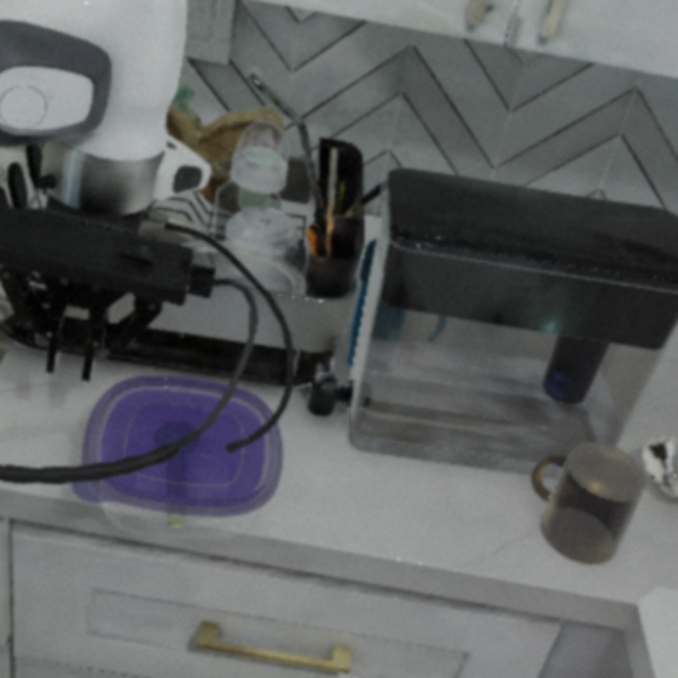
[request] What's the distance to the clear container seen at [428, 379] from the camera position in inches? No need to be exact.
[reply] 36
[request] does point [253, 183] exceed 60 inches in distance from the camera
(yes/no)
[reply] No.
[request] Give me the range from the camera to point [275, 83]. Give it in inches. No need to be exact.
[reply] 50
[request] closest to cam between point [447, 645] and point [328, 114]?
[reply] point [447, 645]
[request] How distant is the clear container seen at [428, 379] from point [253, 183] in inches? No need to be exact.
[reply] 12
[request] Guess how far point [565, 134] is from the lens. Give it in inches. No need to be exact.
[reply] 51
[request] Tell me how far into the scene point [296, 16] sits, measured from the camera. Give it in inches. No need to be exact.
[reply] 48
